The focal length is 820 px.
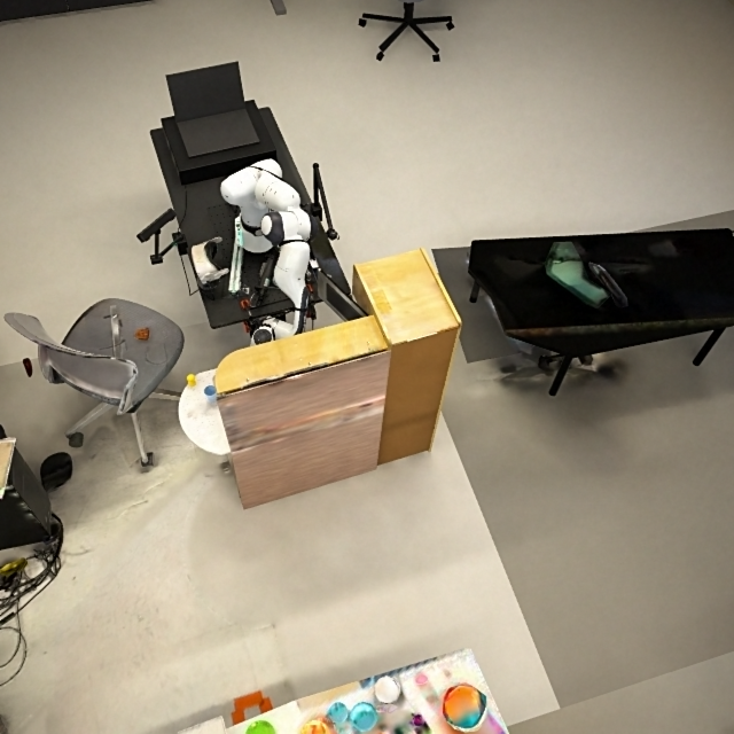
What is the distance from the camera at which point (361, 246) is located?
14.668 ft

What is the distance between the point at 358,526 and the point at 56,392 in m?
1.57

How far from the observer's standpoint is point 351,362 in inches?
114.44

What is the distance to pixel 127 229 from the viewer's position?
4.46 metres

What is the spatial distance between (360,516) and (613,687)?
1.23m

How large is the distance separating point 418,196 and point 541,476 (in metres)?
1.81

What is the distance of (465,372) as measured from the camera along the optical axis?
4059mm

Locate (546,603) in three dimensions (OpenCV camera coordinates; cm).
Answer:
(75.4, 99.5, 345.1)

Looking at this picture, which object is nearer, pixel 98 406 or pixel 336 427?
pixel 336 427

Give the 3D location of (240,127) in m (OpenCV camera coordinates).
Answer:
(-0.582, -1.099, 3.776)

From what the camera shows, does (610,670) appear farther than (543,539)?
No

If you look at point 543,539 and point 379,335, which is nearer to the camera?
point 379,335

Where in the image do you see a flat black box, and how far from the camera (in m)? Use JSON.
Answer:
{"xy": [265, 147], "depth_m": 3.735}

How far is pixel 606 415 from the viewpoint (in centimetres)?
396.0

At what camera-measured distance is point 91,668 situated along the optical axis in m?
3.23

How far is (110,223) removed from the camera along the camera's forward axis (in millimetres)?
4479

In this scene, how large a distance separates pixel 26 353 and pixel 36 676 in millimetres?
1544

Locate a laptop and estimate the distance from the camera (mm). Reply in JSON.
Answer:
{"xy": [211, 114], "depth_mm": 3810}

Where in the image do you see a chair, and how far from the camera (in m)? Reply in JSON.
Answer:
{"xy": [141, 364], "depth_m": 3.460}

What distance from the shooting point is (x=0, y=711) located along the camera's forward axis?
3.13 metres
